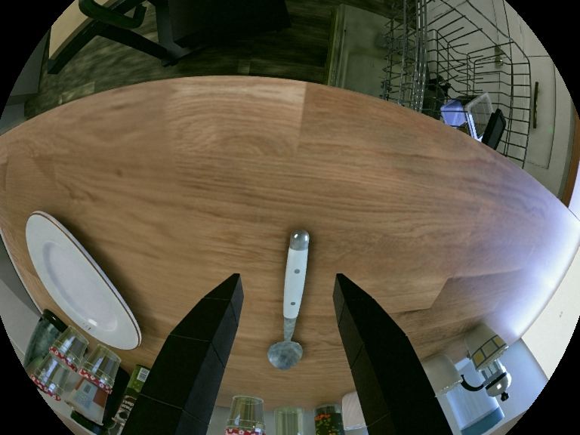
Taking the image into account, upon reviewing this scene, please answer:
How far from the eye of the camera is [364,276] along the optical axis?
17.9 centimetres

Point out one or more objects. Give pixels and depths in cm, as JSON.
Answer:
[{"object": "spoon", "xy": [276, 356], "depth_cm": 21.9}, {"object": "white plate", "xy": [88, 282], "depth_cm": 17.7}]

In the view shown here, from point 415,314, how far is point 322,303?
134 millimetres

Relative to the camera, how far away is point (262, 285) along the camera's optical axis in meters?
0.179

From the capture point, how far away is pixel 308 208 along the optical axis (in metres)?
0.149

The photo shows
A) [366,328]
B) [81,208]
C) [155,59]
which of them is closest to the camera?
[366,328]

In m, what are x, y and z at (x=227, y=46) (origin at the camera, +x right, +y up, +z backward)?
(-0.303, 0.832, -0.758)

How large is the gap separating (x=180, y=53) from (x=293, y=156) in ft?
3.281

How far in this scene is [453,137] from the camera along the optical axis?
127 mm

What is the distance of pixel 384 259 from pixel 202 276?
0.534 feet

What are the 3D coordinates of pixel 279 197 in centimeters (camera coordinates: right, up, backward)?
(-0.8, 1.4, -14.6)

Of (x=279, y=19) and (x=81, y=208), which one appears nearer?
(x=81, y=208)

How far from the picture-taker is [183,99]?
11.4 cm

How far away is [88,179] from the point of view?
130 mm

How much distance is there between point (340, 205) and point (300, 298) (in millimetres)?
86

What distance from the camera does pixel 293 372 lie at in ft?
0.851

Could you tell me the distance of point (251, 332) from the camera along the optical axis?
209 mm

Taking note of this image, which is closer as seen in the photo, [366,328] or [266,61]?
[366,328]
